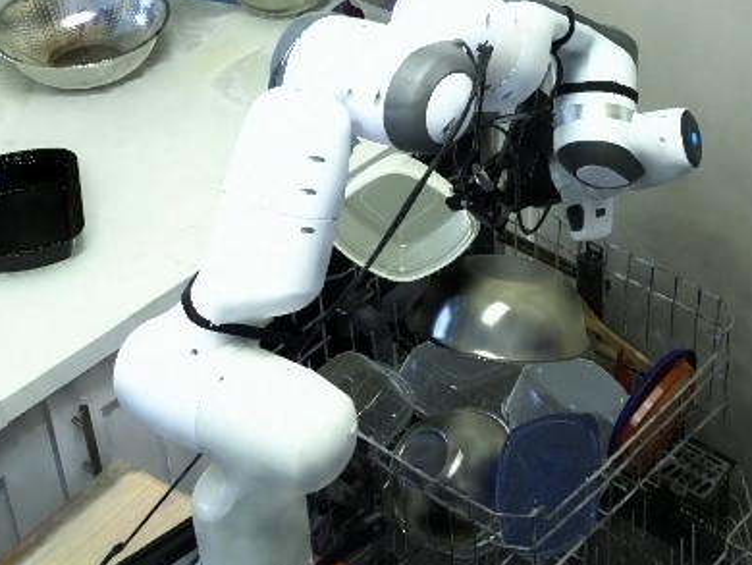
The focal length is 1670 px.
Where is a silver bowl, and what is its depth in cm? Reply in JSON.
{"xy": [523, 321], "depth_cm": 233.3}
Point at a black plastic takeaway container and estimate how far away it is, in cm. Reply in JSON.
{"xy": [43, 203], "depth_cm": 220.4}
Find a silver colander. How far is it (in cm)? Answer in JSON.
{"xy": [33, 31], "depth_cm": 251.9}
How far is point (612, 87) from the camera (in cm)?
186.4
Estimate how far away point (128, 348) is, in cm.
155.8
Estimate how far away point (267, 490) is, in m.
1.505
